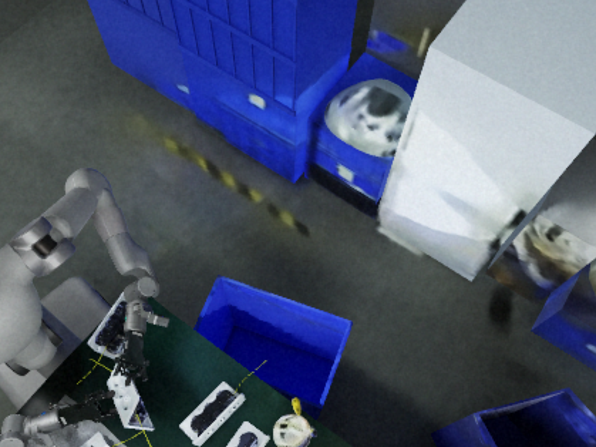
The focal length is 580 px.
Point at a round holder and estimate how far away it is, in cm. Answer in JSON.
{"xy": [290, 432], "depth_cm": 153.4}
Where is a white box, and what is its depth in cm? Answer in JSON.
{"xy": [482, 98], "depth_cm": 174.2}
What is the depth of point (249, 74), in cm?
231.0
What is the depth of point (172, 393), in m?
1.682
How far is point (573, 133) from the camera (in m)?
1.636
